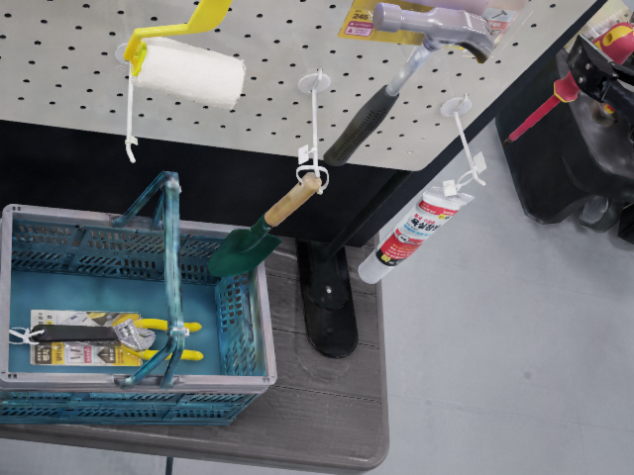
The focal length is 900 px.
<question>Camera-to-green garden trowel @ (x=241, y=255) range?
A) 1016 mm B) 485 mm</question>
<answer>A)</answer>
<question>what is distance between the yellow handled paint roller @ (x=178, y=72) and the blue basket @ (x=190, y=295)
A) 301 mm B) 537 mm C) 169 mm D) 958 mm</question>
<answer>B)</answer>
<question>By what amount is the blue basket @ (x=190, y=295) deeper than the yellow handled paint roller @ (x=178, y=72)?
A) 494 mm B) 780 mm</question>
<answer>A)</answer>
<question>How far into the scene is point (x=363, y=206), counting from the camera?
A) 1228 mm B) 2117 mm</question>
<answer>A)</answer>
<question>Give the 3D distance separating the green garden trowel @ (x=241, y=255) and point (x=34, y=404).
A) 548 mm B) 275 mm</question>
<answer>B)</answer>
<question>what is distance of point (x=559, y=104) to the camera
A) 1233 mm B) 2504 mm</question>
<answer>B)</answer>
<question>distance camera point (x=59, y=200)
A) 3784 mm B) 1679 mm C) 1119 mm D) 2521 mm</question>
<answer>C)</answer>
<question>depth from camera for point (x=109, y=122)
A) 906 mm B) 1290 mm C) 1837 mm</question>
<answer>A)</answer>
